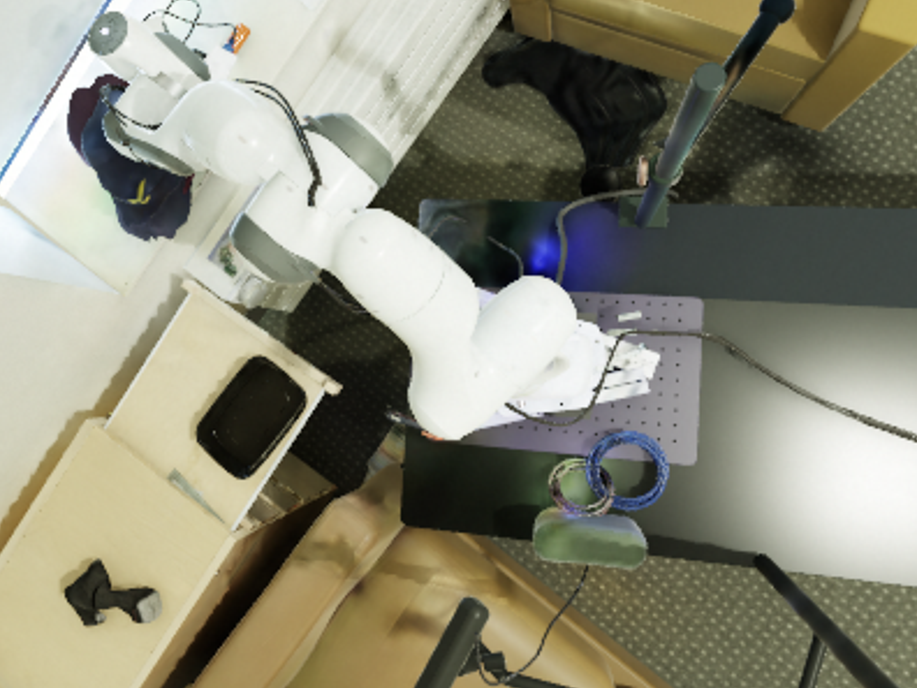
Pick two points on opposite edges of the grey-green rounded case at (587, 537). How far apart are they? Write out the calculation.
Actual size ≈ 17.0 cm
Edge pixels: (535, 533), (645, 543)
Size in pixels = √((645 - 535)² + (543 - 533)²) = 110 px
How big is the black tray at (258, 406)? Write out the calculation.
Actual size ≈ 21.7 cm
Edge pixels: (215, 461), (286, 373)
Size in pixels = √((286 - 215)² + (461 - 373)²) = 113 px
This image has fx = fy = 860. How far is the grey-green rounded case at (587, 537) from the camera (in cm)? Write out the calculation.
Distance = focal length · actual size / size in pixels = 860 · 17.0 / 110 = 132.9 cm
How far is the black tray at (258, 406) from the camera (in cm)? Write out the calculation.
Distance = focal length · actual size / size in pixels = 860 · 21.7 / 113 = 165.2 cm
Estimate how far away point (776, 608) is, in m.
2.066
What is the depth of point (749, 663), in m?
2.071
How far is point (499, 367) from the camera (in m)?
1.084
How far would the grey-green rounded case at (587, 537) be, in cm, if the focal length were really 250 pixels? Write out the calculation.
Distance = focal length · actual size / size in pixels = 250 · 17.0 / 110 = 38.6 cm
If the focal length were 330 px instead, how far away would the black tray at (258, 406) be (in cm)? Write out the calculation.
Distance = focal length · actual size / size in pixels = 330 · 21.7 / 113 = 63.4 cm
